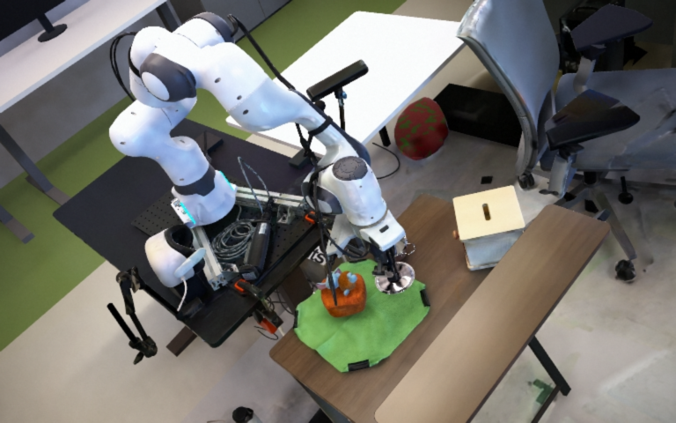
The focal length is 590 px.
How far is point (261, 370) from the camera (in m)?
2.271
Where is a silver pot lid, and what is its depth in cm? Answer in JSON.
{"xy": [383, 285], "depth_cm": 140.3}
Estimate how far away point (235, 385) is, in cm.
225.9
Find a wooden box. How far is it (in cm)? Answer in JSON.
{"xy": [479, 229], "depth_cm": 135.7}
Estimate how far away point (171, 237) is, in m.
1.485
